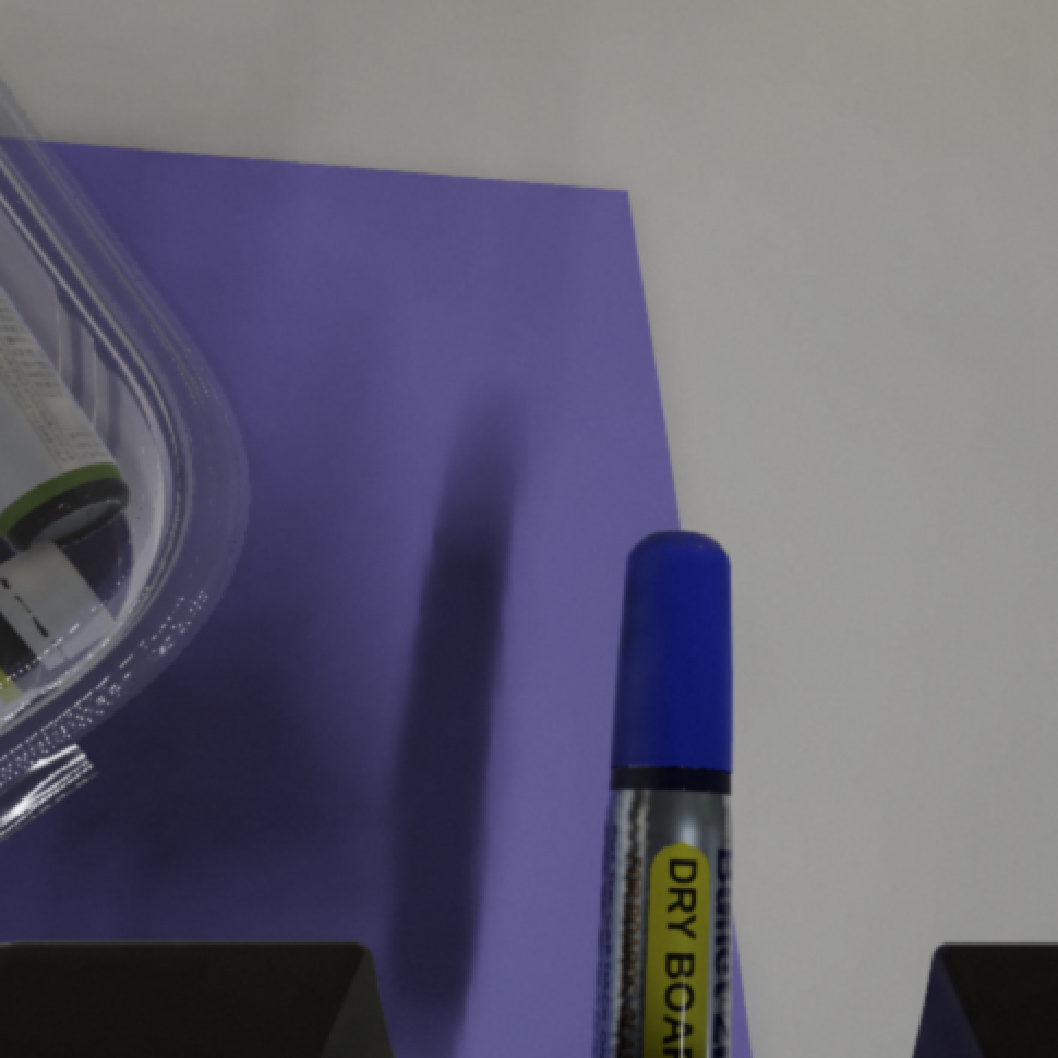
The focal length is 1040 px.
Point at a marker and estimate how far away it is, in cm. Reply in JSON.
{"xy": [675, 1004], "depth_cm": 13.5}
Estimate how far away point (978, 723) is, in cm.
28.4
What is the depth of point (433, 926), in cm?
21.9
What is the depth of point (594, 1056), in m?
0.138
